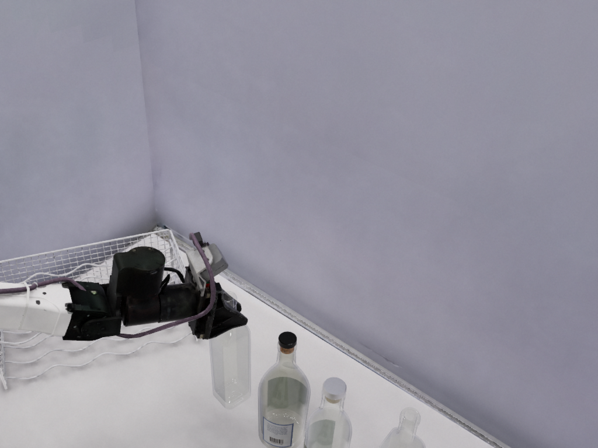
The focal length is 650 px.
The depth of the white wine rack @ (178,253) is 1.34m.
From the lens, point (143,406) is about 1.22m away.
In camera coordinates, point (263,314) has a depth of 1.43m.
The depth of the clear unlabeled bottle @ (228,367) is 1.12m.
In camera coordinates, point (25,381) has a depth of 1.25m.
The estimated depth of point (122,347) from the camera is 1.33m.
The depth of point (80,362) is 1.30m.
The range from the camera to point (128,366) is 1.29m.
